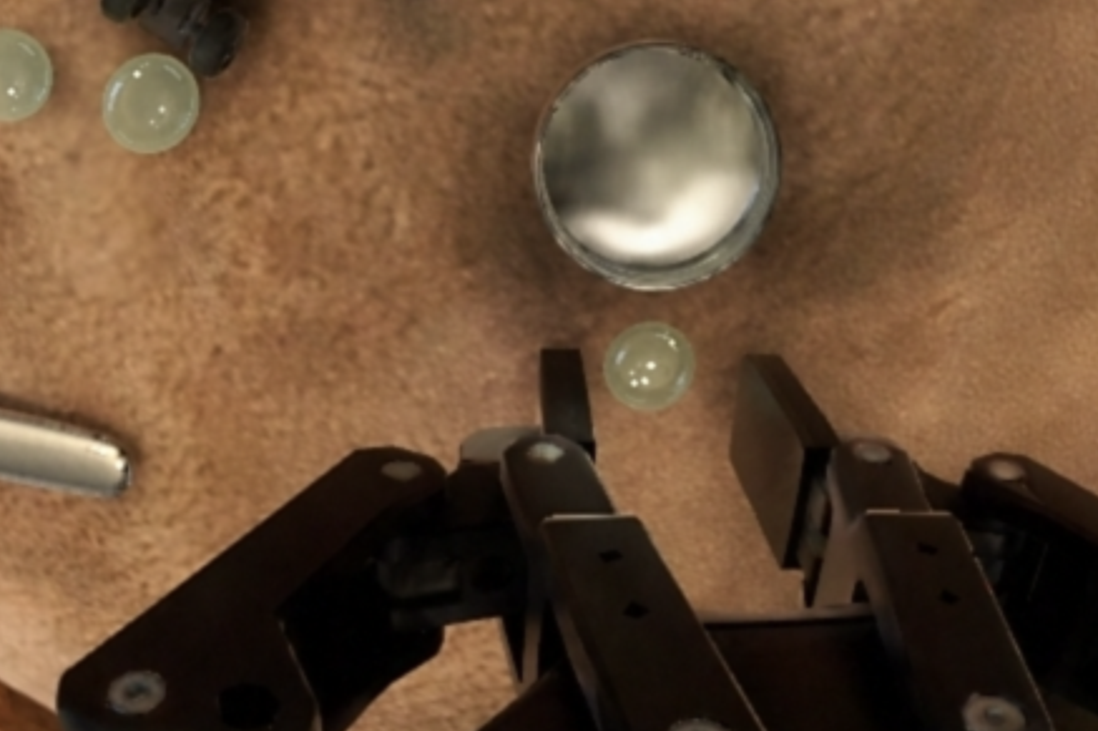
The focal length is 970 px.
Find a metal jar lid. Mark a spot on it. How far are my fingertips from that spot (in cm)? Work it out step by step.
Where the fingertips would meet: pixel (654, 403), depth ~ 16.9 cm
Metal jar lid: pixel (674, 162), depth ~ 16.8 cm
Ahead = object depth - fingertip depth = 16.8 - 16.9 = -0.1 cm
Right of the fingertips ~ 0.3 cm
Down from the fingertips ~ -4.3 cm
Total distance = sqrt(ahead**2 + right**2 + down**2) = sqrt((-0.1)**2 + 0.3**2 + (-4.3)**2) = 4.3 cm
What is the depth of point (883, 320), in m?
0.179
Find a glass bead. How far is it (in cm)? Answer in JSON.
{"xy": [652, 375], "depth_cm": 17.1}
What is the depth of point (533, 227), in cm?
17.3
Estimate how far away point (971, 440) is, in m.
0.188
